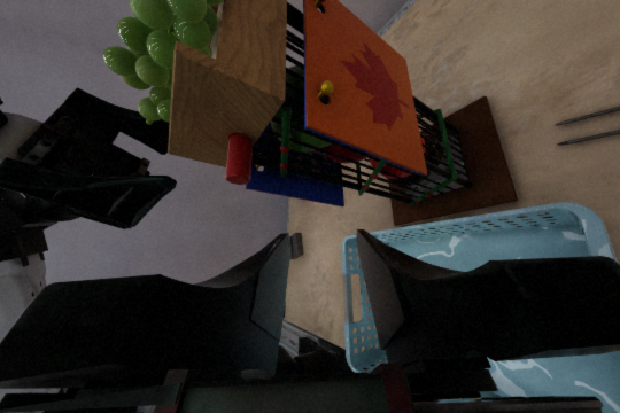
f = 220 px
Prompt: lateral delta fingertips to the black barred tower at (475, 169)
Response: Right: 22.1 cm

Prompt: need to line the fingers up with the sign at (353, 60), which way, left or right?
Response: Right

Prompt: Am I, at my fingertips, closer than 10 cm to the point at (457, 131)? Answer yes or no.
Response: No

Prompt: Need to know: does aligning with the point at (443, 72) require a leftward move of the jaws? Answer yes or no.
Response: No

Prompt: How far forward along the approach axis does the black barred tower at (475, 169) sit relative to the gripper's fingertips?
Response: 14.3 cm

Prompt: left or right for the point at (348, 103)
Response: Right

